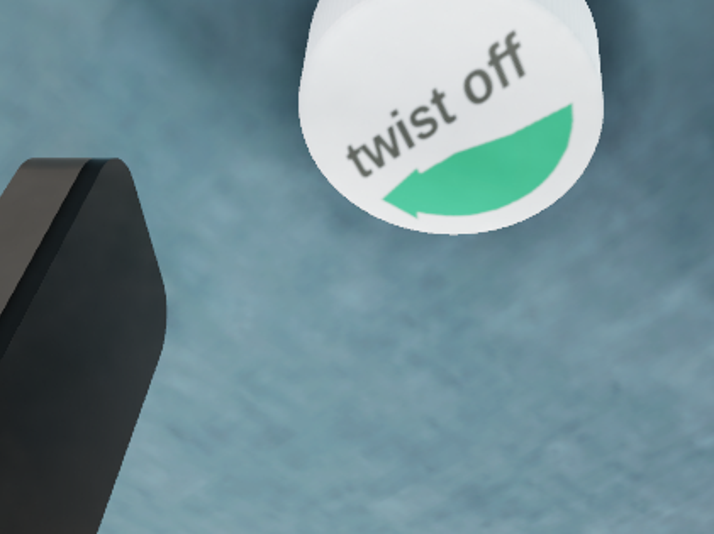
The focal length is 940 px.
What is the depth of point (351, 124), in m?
0.098
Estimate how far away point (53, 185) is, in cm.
7.3
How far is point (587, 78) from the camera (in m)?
0.095
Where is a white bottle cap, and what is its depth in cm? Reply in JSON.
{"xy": [467, 111], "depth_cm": 9.7}
